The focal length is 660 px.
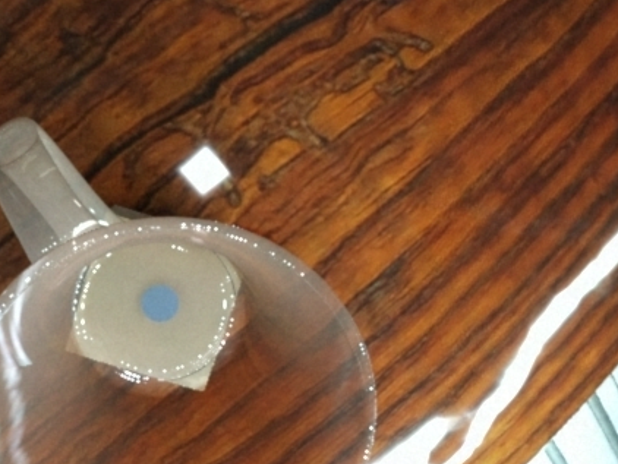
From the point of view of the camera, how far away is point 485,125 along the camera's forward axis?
0.346 meters

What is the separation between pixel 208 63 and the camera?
30.7 cm

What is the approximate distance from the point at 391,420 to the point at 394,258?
8.9cm

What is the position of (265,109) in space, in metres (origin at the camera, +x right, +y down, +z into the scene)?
(-0.020, -0.060, 0.316)

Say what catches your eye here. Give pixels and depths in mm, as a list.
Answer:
- clear glass cup (136,397): 241 mm

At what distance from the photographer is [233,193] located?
1.037 feet

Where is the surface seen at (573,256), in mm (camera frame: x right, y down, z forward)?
(157, 13, 368)

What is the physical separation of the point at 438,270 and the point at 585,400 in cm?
13.9

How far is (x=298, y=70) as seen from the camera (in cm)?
31.8

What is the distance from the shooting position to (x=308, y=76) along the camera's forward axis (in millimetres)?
320

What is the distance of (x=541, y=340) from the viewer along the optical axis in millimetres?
368

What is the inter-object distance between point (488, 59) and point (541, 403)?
19.8 centimetres

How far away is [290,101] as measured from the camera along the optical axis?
0.319 metres

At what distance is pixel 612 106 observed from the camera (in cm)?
36.6
